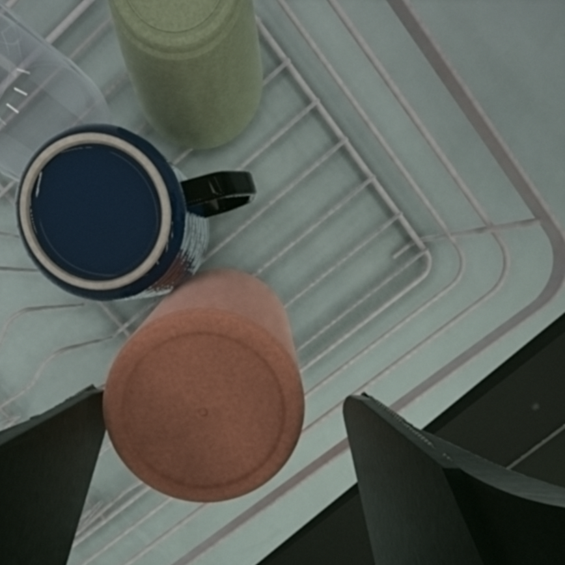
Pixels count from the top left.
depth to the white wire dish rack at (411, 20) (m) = 0.161
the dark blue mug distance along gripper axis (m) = 0.080
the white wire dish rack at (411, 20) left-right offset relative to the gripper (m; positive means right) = +0.072
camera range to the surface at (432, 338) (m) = 0.215
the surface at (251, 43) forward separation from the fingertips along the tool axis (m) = 0.153
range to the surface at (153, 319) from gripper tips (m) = 0.035
